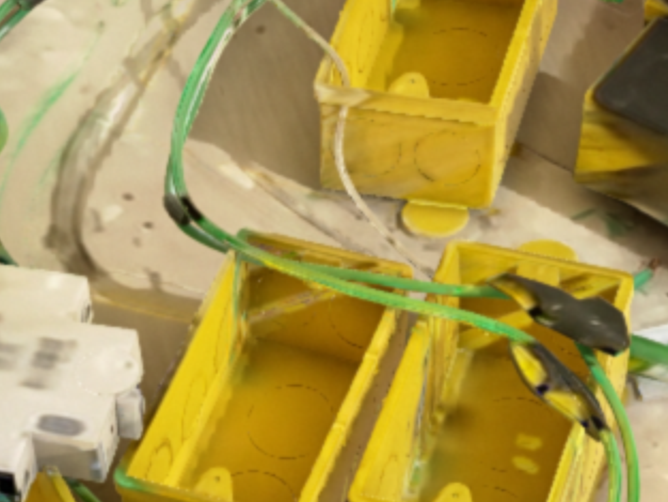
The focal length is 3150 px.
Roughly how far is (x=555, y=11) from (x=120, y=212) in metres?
0.17

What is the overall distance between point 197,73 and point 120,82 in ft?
0.19

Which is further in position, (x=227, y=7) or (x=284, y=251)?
(x=227, y=7)

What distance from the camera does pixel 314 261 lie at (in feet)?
3.04

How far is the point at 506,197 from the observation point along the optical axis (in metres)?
1.01

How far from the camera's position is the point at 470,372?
95.1 centimetres

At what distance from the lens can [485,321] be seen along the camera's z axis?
897 mm

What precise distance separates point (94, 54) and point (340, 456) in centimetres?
22.6

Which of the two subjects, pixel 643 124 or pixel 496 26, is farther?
pixel 496 26

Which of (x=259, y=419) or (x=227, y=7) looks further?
(x=227, y=7)

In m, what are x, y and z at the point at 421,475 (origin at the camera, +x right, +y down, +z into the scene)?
(0.026, 0.066, 0.924)

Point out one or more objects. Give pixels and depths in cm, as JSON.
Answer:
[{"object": "spliced green wires", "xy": [545, 364], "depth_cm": 88.2}]

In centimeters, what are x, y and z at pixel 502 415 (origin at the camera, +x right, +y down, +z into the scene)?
(5.0, 4.9, 93.9)

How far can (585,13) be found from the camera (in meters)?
1.06

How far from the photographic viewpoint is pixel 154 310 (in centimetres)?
97.8

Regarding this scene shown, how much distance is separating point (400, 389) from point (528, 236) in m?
0.12

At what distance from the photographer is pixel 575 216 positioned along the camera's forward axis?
3.275ft

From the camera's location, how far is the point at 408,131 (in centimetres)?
98.0
